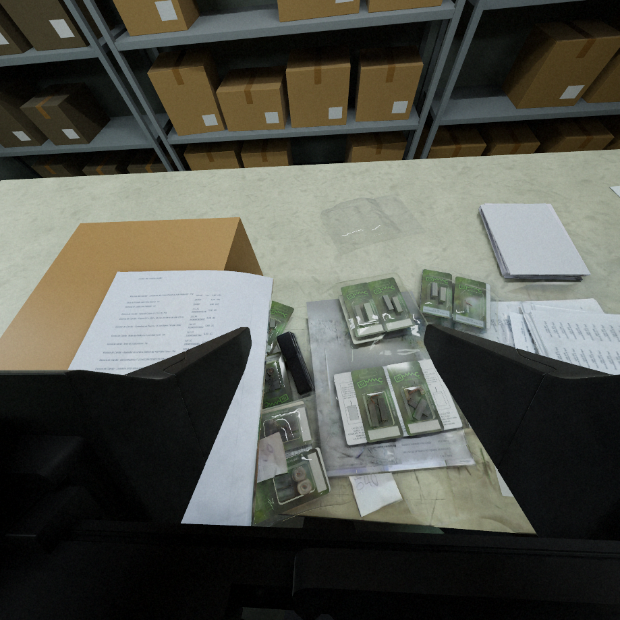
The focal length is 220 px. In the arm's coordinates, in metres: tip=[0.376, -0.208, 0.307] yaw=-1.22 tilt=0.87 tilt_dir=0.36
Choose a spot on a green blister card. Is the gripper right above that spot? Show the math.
Green blister card: at (383, 429)
Going straight down, the gripper lands at: (327, 398)
Gap right in the image ≈ 0.082 m
Gap up in the image ≈ -0.044 m
Image right, in the arm's axes = (cos(yaw), sin(yaw)) = (cos(-1.22), sin(-1.22)) = (0.344, -0.939)
Image up, in the arm's axes = (-sin(yaw), cos(yaw)) = (0.939, 0.344)
Move = gap right × image right + gap up × image up = 0.082 × (0.344, -0.939) + (-0.044) × (0.939, 0.344) = (-0.013, -0.092) m
Target = tip + move = (0.376, -0.208) + (-0.013, -0.092) = (0.363, -0.300) m
Length of the move = √((-0.013)² + (-0.092)²) = 0.093 m
Lined up (within 0.02 m)? 0.093 ≥ 0.02, so no
